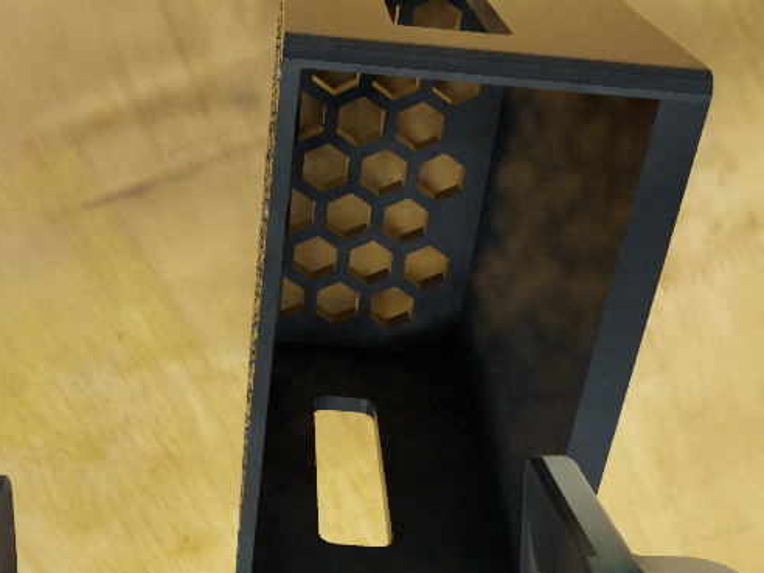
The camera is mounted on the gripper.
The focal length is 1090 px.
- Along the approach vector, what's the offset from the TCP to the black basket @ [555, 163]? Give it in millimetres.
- The black basket @ [555, 163] is 111 mm ahead.
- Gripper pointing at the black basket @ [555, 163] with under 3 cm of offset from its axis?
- No
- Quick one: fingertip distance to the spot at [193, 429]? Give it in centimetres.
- 22.7 cm.
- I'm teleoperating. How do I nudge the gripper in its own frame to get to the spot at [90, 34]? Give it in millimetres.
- The TCP reaches the spot at [90, 34] after a tool-frame translation of 52 mm left, 70 mm up and 186 mm forward.
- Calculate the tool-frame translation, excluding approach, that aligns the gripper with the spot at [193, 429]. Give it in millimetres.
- Aligning the claw with the spot at [193, 429] in the gripper's frame takes 26 mm left and 66 mm down.
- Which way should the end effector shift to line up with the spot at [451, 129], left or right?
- right
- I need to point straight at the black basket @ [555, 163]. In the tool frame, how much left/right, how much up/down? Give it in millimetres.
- It's 69 mm right and 40 mm up in the gripper's frame.
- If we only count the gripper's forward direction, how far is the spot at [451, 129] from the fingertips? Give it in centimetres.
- Looks like 18.2 cm.
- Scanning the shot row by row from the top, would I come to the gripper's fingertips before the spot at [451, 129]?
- No.
